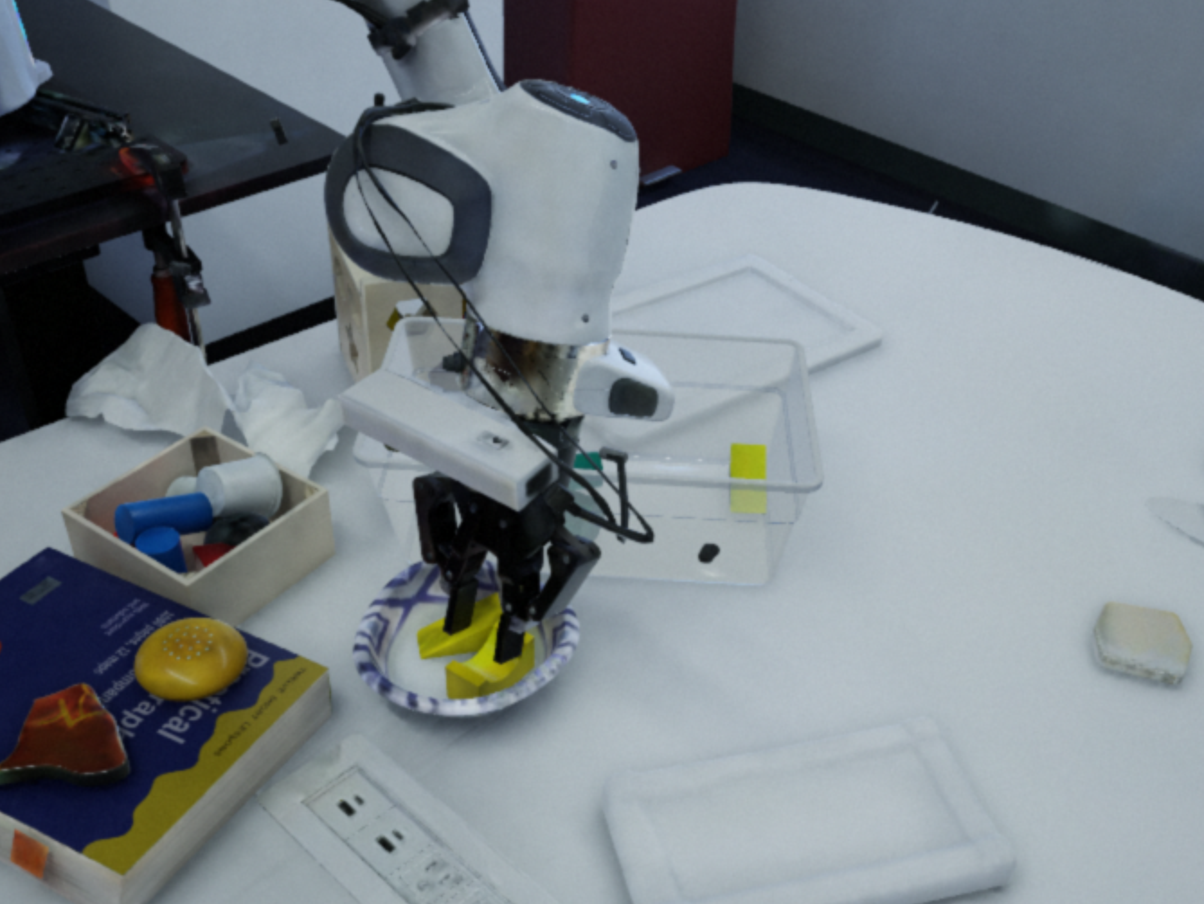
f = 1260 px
In this picture, how far from the camera is the reddish-brown toy food at pixel (63, 724)?
Answer:
roughly 74.4 centimeters
Is the toy bun's width bigger than 4.8 centimeters?
Answer:
yes
What is the true 3D distance from the reddish-brown toy food at pixel (63, 724) to the white power sockets at pixel (416, 845)?
Answer:
roughly 21.9 centimeters
